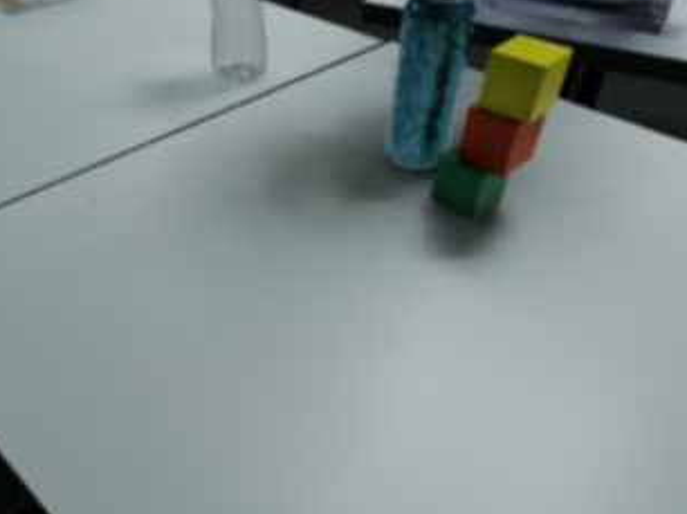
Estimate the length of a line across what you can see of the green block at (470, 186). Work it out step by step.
Real size ≈ 7.2 cm
Endpoints: (436, 166), (498, 203)
Apparent size = √((498 - 436)² + (203 - 166)²) = 72 px
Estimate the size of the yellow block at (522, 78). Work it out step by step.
Real size ≈ 6.9 cm
Endpoints: (509, 117), (536, 38)
Apparent size = √((536 - 509)² + (117 - 38)²) = 83 px
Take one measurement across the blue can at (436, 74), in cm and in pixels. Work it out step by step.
Real size ≈ 6.4 cm
Endpoints: (395, 68), (462, 79)
Apparent size = √((462 - 395)² + (79 - 68)²) = 68 px
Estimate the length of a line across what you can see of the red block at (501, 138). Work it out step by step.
Real size ≈ 6.7 cm
Endpoints: (462, 130), (536, 146)
Apparent size = √((536 - 462)² + (146 - 130)²) = 76 px
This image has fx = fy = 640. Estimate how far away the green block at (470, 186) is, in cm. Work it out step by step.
Depth = focal length × real size / apparent size = 640 × 7.2 / 72 = 64.0 cm
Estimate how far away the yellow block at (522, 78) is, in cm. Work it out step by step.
Depth = focal length × real size / apparent size = 640 × 6.9 / 83 = 53.2 cm
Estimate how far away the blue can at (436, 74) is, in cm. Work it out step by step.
Depth = focal length × real size / apparent size = 640 × 6.4 / 68 = 60.2 cm
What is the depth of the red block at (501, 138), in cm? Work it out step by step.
Depth = focal length × real size / apparent size = 640 × 6.7 / 76 = 56.4 cm
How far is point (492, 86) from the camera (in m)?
0.537
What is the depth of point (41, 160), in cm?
68.4
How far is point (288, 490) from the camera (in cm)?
39.8
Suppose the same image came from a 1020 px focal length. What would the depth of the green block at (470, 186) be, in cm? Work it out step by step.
Depth = focal length × real size / apparent size = 1020 × 7.2 / 72 = 102.0 cm
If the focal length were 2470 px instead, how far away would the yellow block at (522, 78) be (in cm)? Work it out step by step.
Depth = focal length × real size / apparent size = 2470 × 6.9 / 83 = 205.3 cm
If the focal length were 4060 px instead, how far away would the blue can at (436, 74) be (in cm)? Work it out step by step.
Depth = focal length × real size / apparent size = 4060 × 6.4 / 68 = 382.1 cm
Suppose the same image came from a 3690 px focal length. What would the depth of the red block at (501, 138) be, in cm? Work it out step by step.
Depth = focal length × real size / apparent size = 3690 × 6.7 / 76 = 325.3 cm
